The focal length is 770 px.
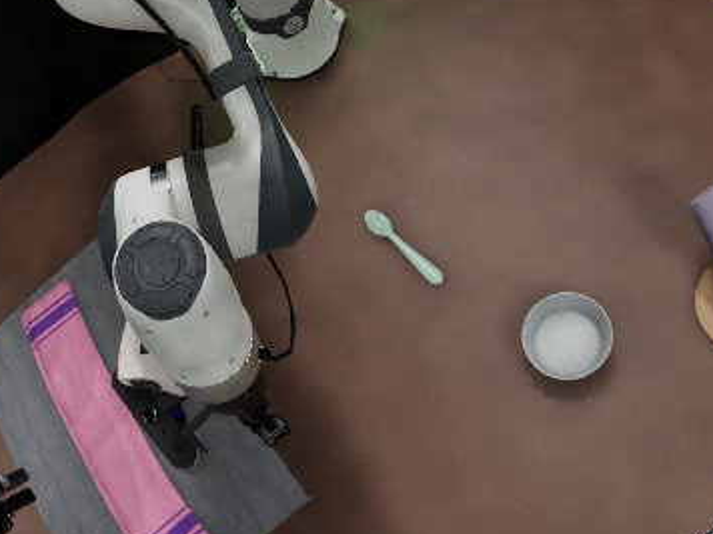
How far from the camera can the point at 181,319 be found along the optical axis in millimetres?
533

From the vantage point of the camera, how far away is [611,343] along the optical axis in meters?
0.946

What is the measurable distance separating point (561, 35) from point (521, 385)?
577 millimetres

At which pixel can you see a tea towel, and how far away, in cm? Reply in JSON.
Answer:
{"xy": [161, 515], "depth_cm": 96.8}

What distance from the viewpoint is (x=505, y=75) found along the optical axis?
3.865 feet

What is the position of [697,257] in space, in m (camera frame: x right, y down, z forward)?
(0.473, -0.014, 0.997)

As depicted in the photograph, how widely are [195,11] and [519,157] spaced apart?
653mm

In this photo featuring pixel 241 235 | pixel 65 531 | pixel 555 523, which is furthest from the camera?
pixel 65 531

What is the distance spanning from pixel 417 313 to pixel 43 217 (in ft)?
2.350

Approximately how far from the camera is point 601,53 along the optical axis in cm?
114.9

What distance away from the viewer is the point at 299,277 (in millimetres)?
1146

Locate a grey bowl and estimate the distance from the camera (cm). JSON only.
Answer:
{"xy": [573, 323], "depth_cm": 100.9}

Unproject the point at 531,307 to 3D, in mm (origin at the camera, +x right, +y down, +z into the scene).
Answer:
(240, 56, 1037)

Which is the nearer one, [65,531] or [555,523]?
[555,523]

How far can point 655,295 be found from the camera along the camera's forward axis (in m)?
0.995

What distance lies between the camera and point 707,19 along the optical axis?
1123 millimetres

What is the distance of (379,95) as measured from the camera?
48.18 inches

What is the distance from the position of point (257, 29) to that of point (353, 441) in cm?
63.2

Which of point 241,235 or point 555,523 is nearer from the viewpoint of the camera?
point 241,235
